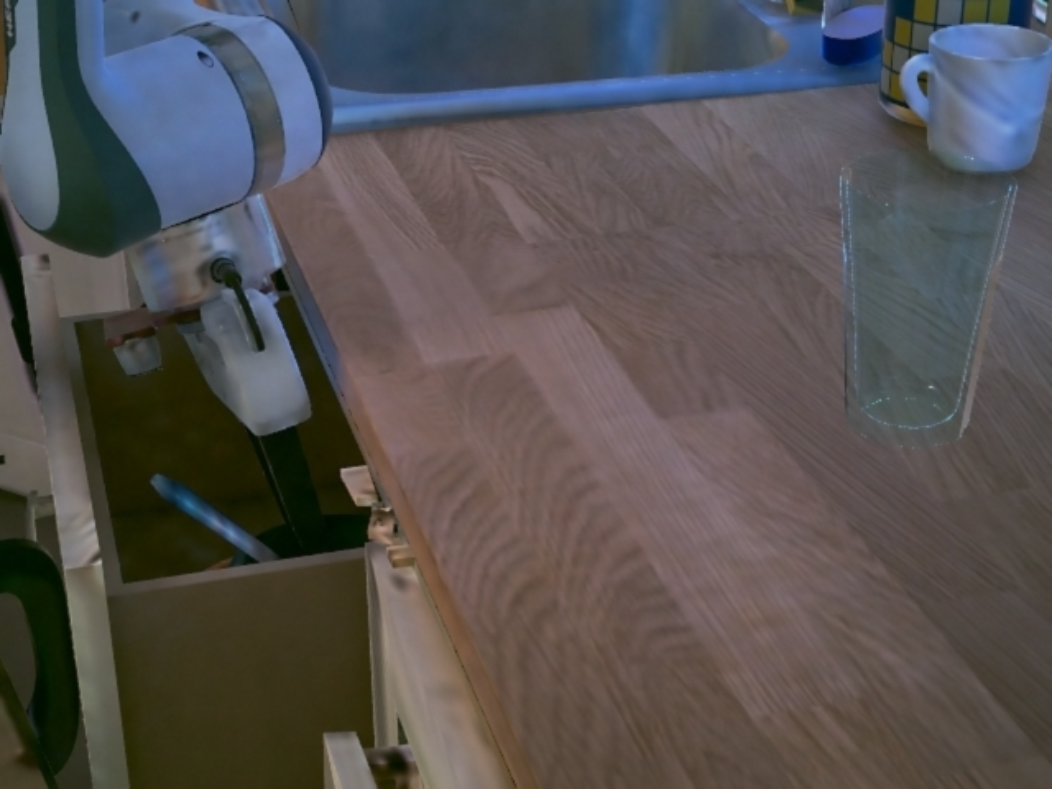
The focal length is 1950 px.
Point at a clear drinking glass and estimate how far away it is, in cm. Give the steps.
Location: (944, 234)
Opposite edges: (928, 149), (928, 446)
Apparent size = 446 - 149 = 297 px
True size ≈ 15.0 cm
Depth = focal length * true size / apparent size = 1950 * 15.0 / 297 = 98.5 cm
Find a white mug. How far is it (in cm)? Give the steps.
Location: (1000, 89)
Opposite edges: (900, 74), (1045, 106)
Apparent size = sqrt((1045 - 900)^2 + (106 - 74)^2) = 148 px
True size ≈ 9.9 cm
Depth = focal length * true size / apparent size = 1950 * 9.9 / 148 = 130.4 cm
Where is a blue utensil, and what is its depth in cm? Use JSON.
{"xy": [170, 492], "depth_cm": 118.9}
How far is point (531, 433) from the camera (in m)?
1.001
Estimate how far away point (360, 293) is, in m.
1.157
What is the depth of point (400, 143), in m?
1.387
